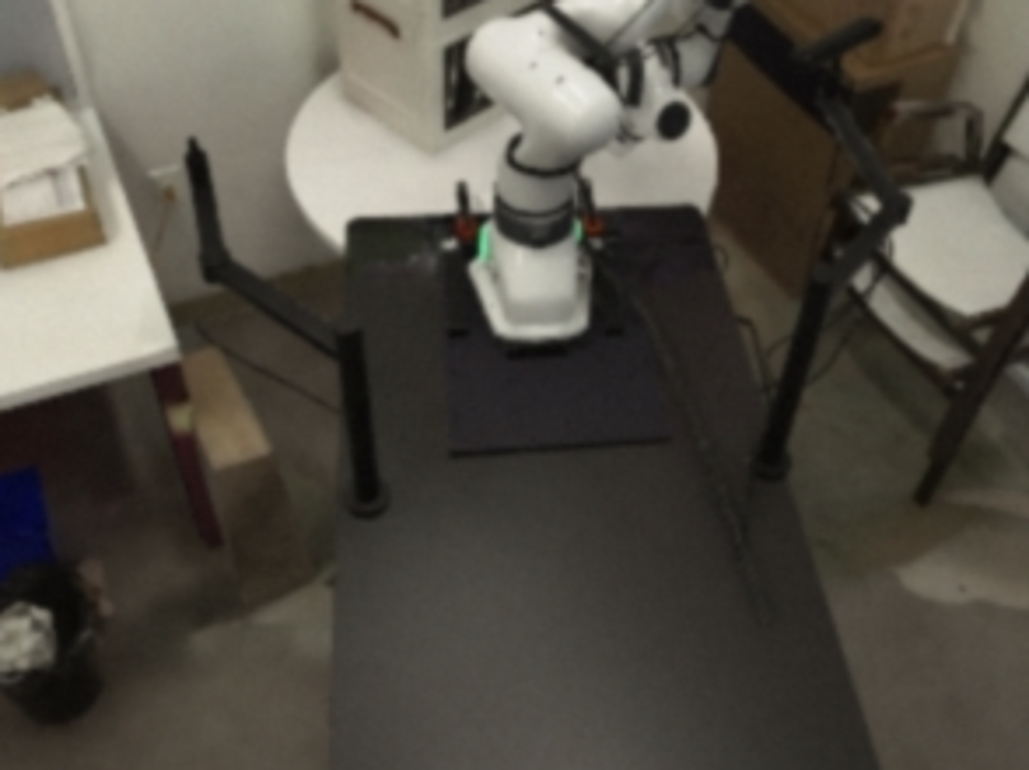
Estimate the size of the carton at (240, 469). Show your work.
Actual size ≈ 54.9 cm
Edge pixels: (200, 350), (281, 591)
Apparent size = sqrt((281 - 200)^2 + (591 - 350)^2) = 254 px
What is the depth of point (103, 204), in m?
2.141
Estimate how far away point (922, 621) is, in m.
2.426
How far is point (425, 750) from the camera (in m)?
1.209
